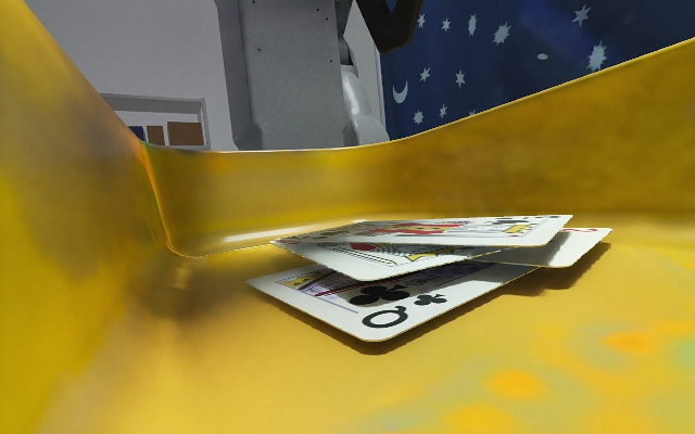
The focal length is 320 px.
### Tell me by how much the spot at column 305, row 71 is farther from the camera than the spot at column 76, row 318.
A: 53 centimetres B: 31 centimetres C: 92 centimetres D: 18 centimetres
A: 53 centimetres

### Is it the case that the spot at column 324, row 141 is closer to the camera than the spot at column 579, row 286?
A: Yes B: No
B: No

### How far from the camera would you say the spot at column 198, row 352 is?
A: 5 centimetres B: 3 centimetres
A: 5 centimetres

### How far away from the viewer does the spot at column 134, row 263 sit?
A: 7 centimetres B: 13 centimetres C: 4 centimetres
A: 7 centimetres

